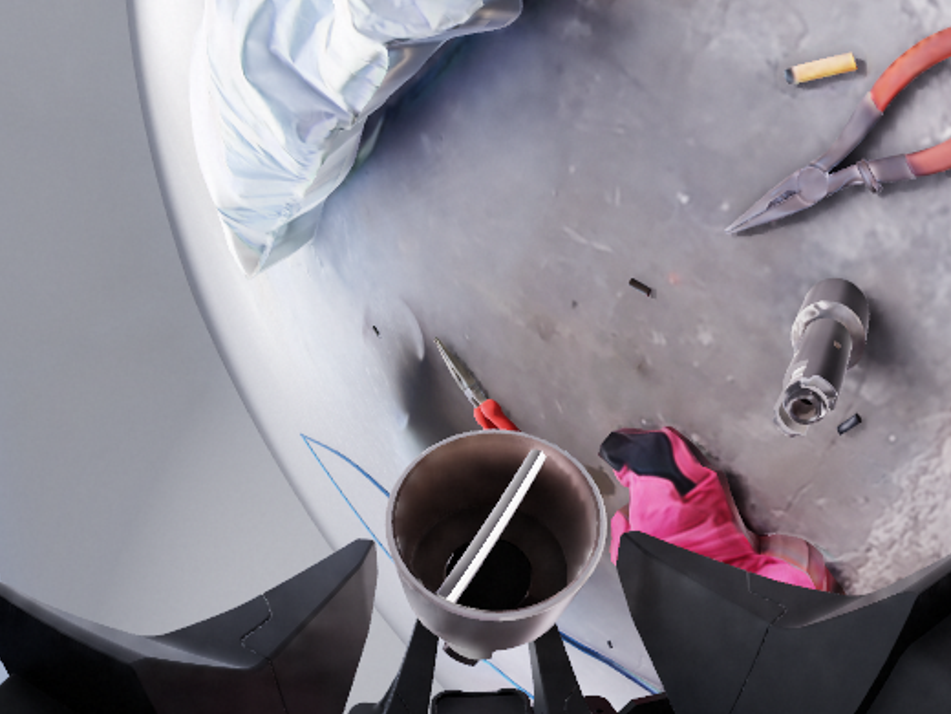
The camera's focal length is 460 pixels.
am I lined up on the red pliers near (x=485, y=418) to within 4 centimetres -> No
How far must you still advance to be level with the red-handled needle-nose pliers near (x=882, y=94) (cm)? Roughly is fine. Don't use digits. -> Three centimetres
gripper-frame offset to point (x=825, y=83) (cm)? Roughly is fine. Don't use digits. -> Sixteen centimetres to the right / sixteen centimetres up / five centimetres forward
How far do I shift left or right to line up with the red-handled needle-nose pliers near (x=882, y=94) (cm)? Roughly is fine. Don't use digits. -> Seventeen centimetres to the right
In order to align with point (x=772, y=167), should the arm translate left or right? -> Right
